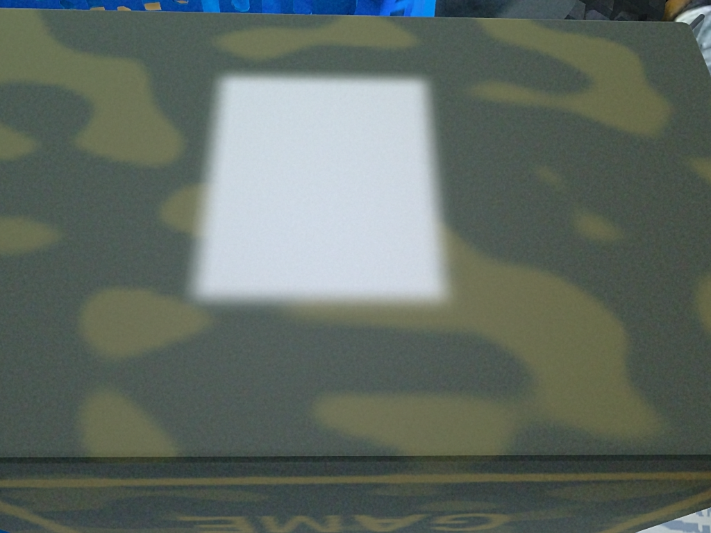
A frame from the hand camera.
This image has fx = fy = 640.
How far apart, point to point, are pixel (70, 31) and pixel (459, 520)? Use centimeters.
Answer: 5.3 cm
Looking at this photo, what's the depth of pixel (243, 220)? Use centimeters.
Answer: 4.4 cm
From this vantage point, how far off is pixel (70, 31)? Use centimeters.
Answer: 5.3 cm
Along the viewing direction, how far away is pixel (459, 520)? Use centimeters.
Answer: 5.6 cm
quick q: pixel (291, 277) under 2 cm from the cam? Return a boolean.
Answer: false
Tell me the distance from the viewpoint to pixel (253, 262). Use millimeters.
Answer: 42 mm
